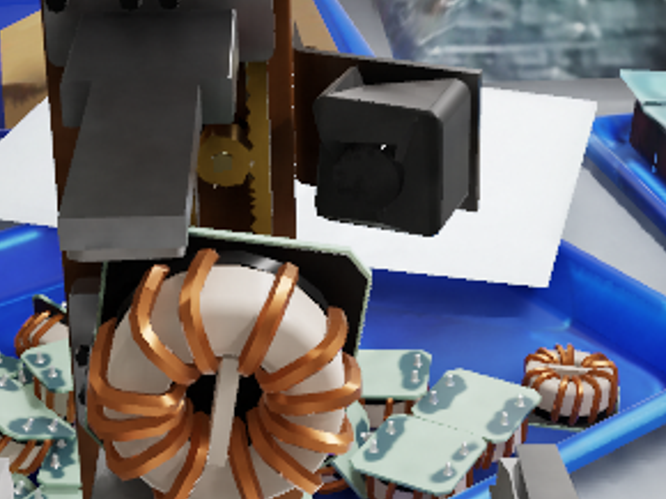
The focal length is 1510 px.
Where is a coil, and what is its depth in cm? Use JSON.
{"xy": [239, 323], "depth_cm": 19.0}
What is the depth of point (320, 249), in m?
0.201
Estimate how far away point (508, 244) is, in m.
0.619
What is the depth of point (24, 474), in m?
0.497
